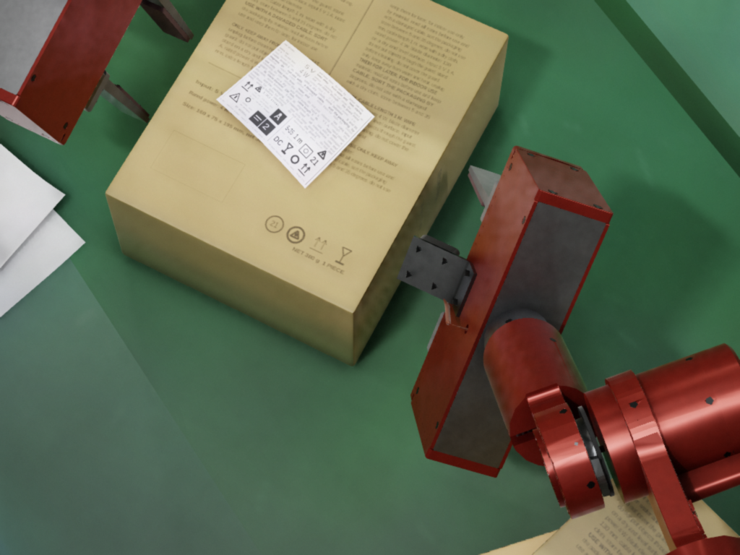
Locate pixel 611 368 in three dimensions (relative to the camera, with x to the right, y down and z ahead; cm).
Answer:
(15.4, 5.8, 110.0)

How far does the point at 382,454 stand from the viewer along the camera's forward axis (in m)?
1.083

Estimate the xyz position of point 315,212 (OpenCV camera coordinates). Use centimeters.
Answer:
(-3.3, -3.9, 104.9)

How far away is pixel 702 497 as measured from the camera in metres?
0.768

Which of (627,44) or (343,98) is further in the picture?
(627,44)

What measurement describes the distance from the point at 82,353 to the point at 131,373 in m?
0.035

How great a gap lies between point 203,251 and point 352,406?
0.138 metres

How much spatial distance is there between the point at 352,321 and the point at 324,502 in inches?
4.73

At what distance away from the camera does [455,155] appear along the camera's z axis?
43.38 inches

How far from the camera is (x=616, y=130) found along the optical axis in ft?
3.810

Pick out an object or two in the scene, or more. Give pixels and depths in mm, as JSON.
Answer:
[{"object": "white label", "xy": [268, 97], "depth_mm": 1074}]

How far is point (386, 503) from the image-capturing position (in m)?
1.072

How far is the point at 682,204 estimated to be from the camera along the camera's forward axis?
3.742ft

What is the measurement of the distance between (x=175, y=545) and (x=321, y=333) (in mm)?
158

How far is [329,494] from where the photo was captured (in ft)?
3.527

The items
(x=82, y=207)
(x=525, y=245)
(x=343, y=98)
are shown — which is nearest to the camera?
(x=525, y=245)

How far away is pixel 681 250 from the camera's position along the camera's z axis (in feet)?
3.703

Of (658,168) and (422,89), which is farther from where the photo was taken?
(658,168)
